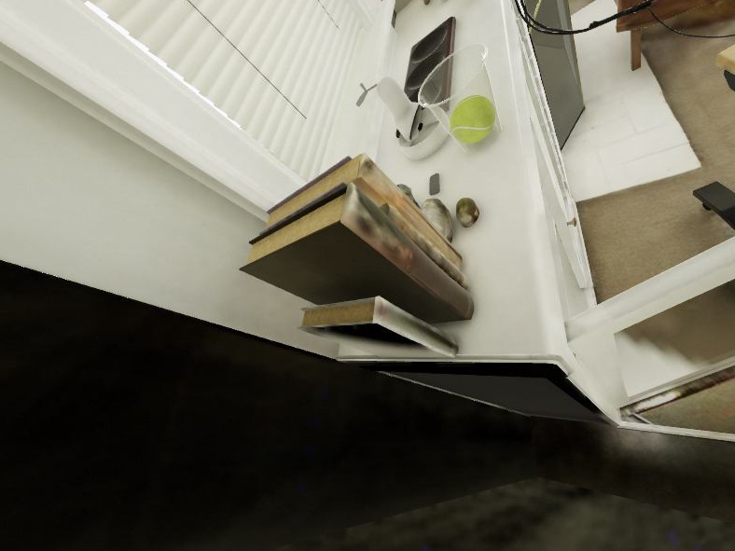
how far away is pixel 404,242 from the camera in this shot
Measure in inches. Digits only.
8.9
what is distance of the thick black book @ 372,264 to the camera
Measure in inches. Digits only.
8.9
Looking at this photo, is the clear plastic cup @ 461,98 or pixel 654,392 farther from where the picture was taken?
pixel 654,392
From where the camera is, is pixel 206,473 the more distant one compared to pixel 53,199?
yes
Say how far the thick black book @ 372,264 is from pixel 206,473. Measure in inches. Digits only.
10.6
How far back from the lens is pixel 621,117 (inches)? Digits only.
58.5
